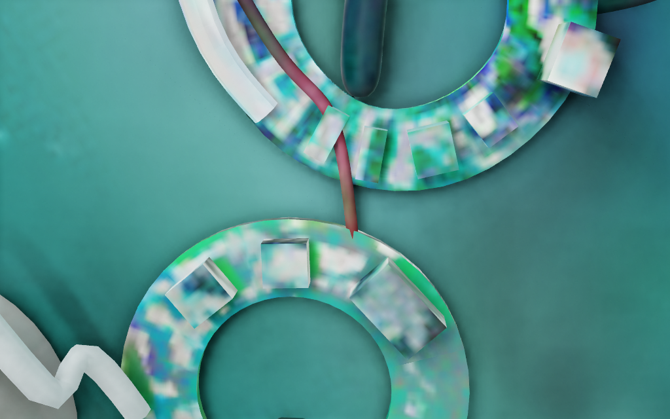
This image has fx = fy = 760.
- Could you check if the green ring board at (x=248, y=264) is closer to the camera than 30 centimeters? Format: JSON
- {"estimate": true}
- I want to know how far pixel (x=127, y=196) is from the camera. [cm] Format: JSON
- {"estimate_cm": 12.5}
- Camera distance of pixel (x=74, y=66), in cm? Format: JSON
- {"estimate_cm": 12.1}
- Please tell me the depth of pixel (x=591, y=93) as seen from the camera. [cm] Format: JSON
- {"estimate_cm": 10.8}
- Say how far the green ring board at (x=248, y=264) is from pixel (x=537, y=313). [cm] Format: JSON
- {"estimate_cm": 4.8}
